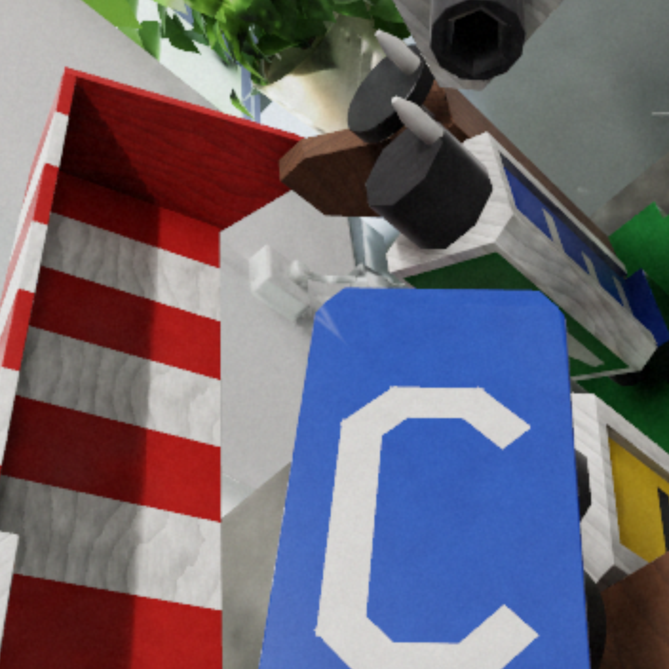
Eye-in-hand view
the depth at point (x=33, y=559)?
[A] 51.2 centimeters [B] 24.6 centimeters
[B] 24.6 centimeters
Point (x=411, y=187) is how far from the camera?
[A] 61.8 centimeters [B] 135.8 centimeters [C] 28.1 centimeters
[C] 28.1 centimeters
Say the depth of point (x=329, y=346).
[A] 30.6 centimeters [B] 14.4 centimeters
[B] 14.4 centimeters
Point (x=2, y=422) — depth?
[A] 22.6 centimeters [B] 38.4 centimeters
[A] 22.6 centimeters
When you look at this photo, can you tell me which of the two, point (x=337, y=516) or point (x=168, y=392), is positioned farther away from the camera that took it?
[A] point (x=337, y=516) [B] point (x=168, y=392)
[B] point (x=168, y=392)
Tell me the distance between point (x=329, y=346) and point (x=337, y=516). I need it in cm.
2.9 centimeters
What's the depth to point (x=82, y=666)?
[A] 23.1 centimeters [B] 12.5 centimeters
[A] 23.1 centimeters
Please give distance of point (x=2, y=422) from point (x=168, y=392).
[A] 12.8 centimeters [B] 5.5 centimeters [C] 3.6 centimeters [D] 8.4 centimeters
[D] 8.4 centimeters
